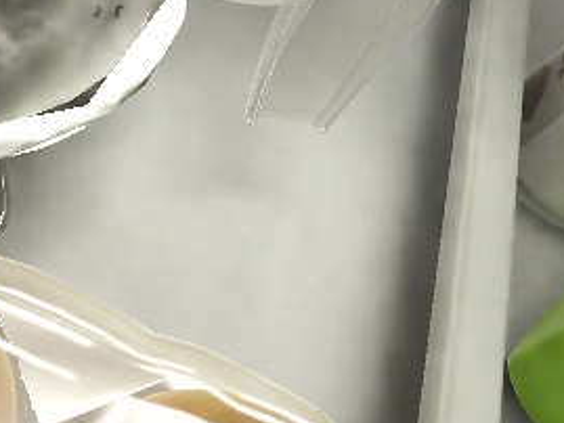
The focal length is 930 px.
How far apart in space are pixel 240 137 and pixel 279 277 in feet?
0.11

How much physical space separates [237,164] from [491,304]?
65mm

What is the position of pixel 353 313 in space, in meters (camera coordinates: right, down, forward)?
(0.015, 0.022, 0.200)

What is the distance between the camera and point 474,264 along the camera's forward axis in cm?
17.6

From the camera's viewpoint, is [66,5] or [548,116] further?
[548,116]

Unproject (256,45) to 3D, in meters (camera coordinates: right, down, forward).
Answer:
(-0.006, -0.041, 0.224)

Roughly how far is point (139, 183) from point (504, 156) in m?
0.08

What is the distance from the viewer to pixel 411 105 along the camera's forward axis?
0.769 ft

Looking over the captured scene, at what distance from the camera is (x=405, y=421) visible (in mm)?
194

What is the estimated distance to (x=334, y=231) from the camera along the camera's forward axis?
0.21 meters

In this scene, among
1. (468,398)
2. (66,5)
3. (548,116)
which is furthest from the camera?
(548,116)

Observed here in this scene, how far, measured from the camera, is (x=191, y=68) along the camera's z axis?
213mm

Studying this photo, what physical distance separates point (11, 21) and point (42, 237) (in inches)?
1.80

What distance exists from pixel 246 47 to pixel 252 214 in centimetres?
4.5

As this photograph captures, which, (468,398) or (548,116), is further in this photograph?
(548,116)

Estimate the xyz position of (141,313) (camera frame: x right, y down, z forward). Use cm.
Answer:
(-2.7, 2.0, 18.2)

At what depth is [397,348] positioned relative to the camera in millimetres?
201

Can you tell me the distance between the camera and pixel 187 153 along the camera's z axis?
20.2cm

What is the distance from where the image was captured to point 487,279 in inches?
6.93

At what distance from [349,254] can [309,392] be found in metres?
0.03

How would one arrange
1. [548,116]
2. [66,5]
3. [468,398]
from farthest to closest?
[548,116] → [66,5] → [468,398]

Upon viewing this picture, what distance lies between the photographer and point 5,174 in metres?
0.14
